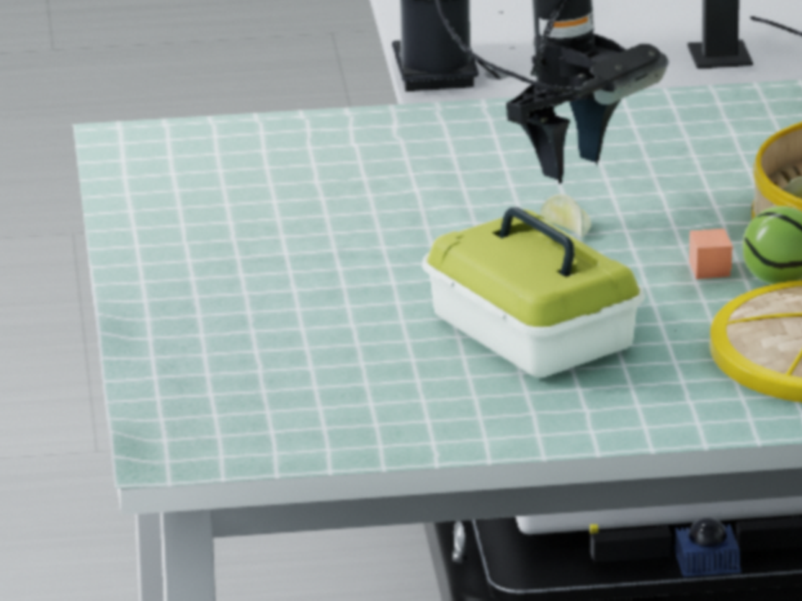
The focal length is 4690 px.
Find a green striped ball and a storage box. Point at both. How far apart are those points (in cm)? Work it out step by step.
Green striped ball: at (788, 250), depth ≈ 436.4 cm
Storage box: at (570, 319), depth ≈ 422.3 cm
Difference in the image plane ≈ 21.4 cm
Depth difference = 436.4 - 422.3 = 14.1 cm
Total distance = sqrt(difference in the image plane^2 + depth difference^2) = sqrt(21.4^2 + 14.1^2) = 25.6 cm
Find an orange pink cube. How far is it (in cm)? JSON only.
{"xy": [719, 255], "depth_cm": 441.4}
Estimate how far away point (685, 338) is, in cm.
431.4
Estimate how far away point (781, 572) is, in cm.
515.2
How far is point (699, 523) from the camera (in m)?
5.15
